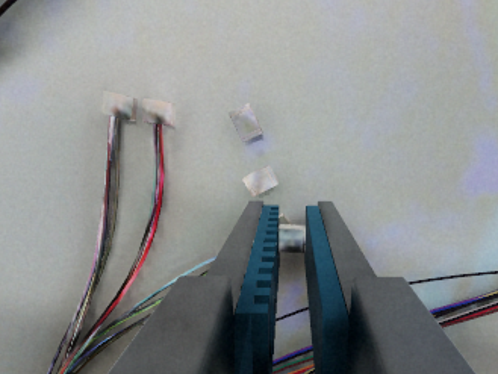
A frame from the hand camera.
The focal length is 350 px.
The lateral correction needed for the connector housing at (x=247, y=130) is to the left.
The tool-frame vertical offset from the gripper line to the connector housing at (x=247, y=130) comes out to 1 inch up.
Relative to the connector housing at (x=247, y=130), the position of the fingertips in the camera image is lower.
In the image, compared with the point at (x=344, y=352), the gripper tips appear higher.
